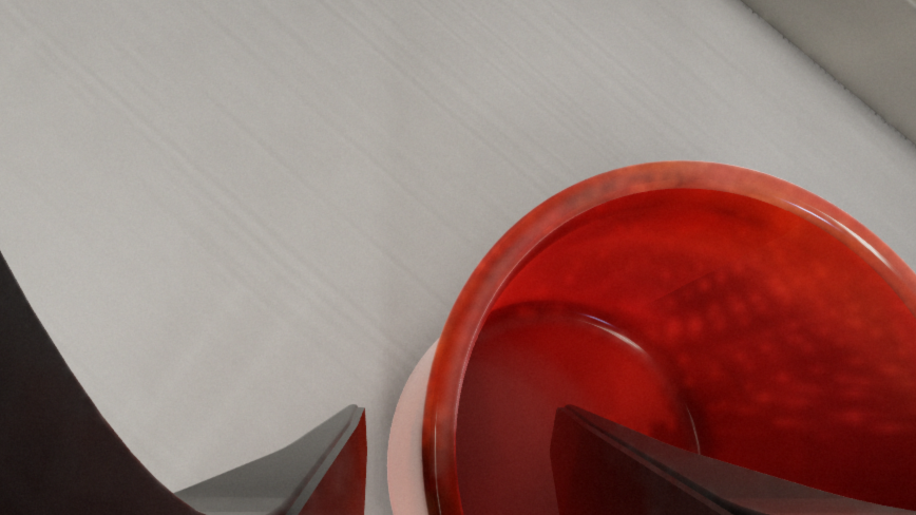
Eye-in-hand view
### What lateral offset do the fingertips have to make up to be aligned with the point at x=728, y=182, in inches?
right: 1.7 in

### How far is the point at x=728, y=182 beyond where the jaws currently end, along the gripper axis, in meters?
about 0.024 m

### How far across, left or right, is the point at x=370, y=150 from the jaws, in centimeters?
left: 1.8 cm

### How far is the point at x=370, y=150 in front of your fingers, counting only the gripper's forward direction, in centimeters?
about 9.5 cm

